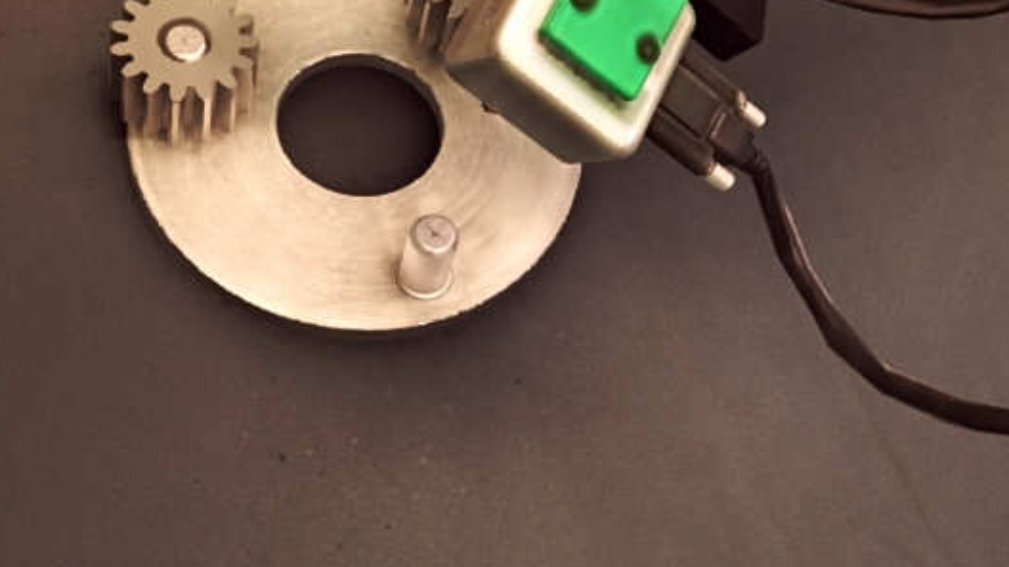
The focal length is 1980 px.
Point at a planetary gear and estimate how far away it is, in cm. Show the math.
Position in the image: (174, 100)
Edges: (109, 57), (257, 69)
Span in the image = √((257 - 109)² + (69 - 57)²) = 148 px
True span ≈ 4.2 cm
Depth = focal length × true span / span in the image = 1980 × 4.2 / 148 = 56.2 cm
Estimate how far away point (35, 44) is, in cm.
59.8
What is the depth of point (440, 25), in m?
0.609
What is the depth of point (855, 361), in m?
0.435
